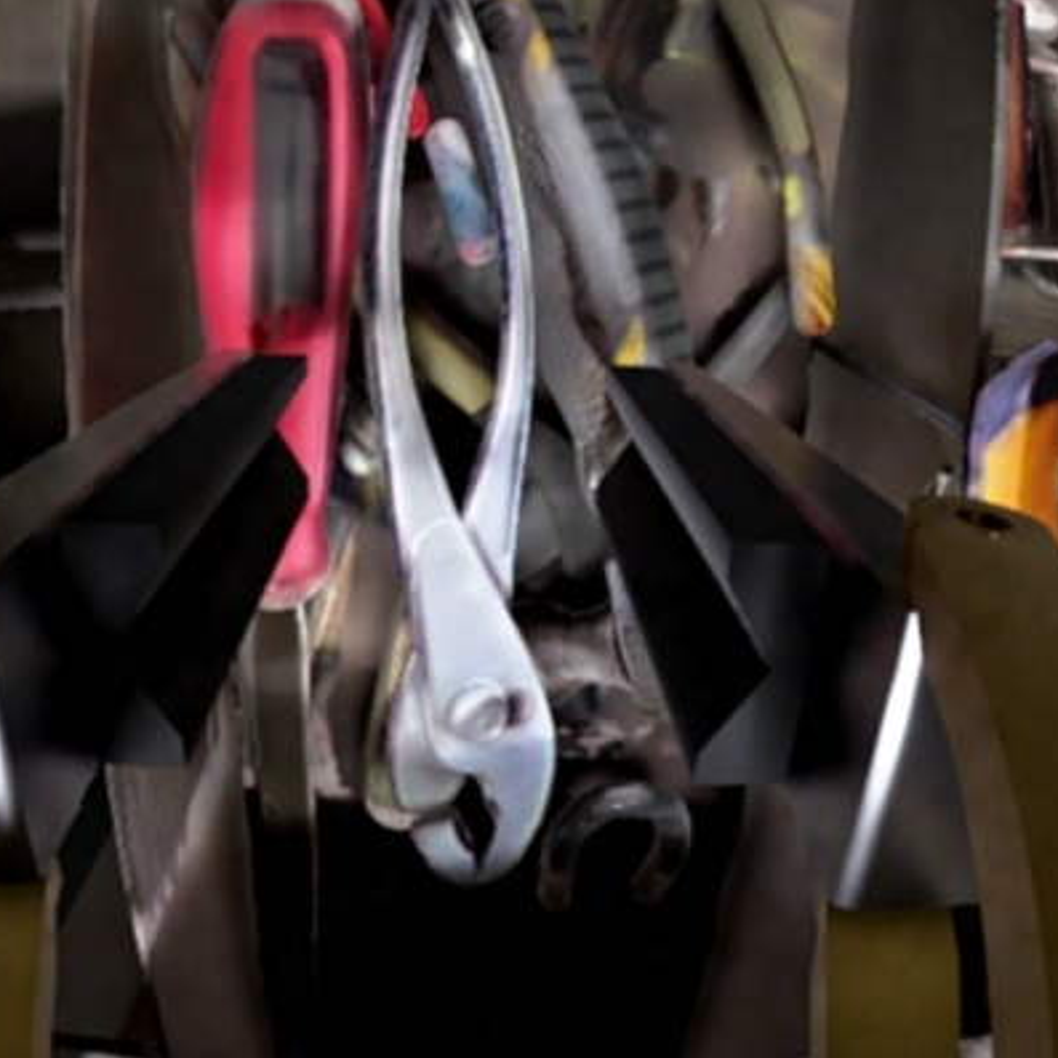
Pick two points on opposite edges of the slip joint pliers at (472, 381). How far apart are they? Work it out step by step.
Real span: about 2.9 cm
Edge pixels: (371, 387), (532, 378)
Span in pixels = sqrt((532 - 371)^2 + (387 - 378)^2) = 161 px
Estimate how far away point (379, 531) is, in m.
0.225
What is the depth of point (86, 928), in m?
0.253
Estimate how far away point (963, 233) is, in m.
0.149
